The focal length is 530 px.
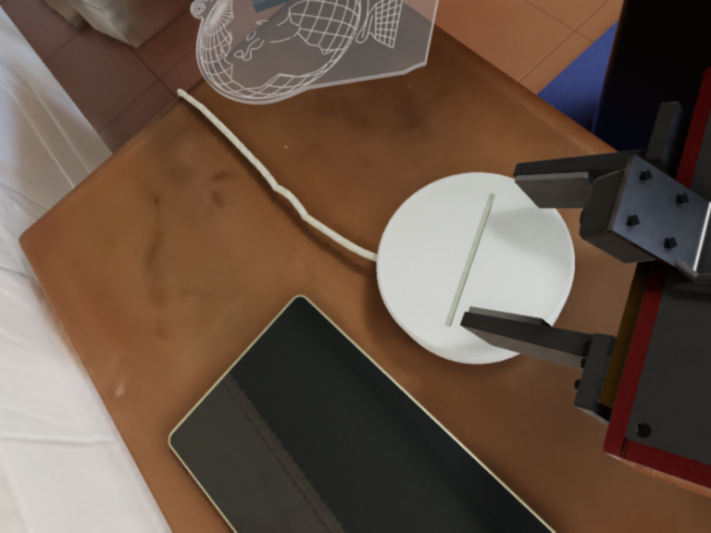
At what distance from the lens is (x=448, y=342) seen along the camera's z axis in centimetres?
26.8

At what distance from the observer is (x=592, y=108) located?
856mm

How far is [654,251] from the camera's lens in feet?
0.54

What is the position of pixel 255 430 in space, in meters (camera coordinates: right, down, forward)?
(-0.057, 0.094, 0.306)

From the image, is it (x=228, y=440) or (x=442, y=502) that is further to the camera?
(x=228, y=440)

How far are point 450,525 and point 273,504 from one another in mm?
95

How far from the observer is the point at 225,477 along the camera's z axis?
0.990 ft

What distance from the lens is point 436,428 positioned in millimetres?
279

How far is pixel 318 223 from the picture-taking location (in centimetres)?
33.3

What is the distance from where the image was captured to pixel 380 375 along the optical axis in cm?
29.7

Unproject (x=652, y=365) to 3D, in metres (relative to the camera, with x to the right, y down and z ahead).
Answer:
(0.094, 0.032, 0.166)

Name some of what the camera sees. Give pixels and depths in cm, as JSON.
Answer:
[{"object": "white lamp cord", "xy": [193, 101], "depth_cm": 40.3}]

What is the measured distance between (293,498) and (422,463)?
0.07 meters

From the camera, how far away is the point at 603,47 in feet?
2.91

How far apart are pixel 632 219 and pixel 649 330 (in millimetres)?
39

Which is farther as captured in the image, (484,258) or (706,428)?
(484,258)

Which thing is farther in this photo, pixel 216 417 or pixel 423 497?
pixel 216 417

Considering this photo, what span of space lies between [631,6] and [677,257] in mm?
503
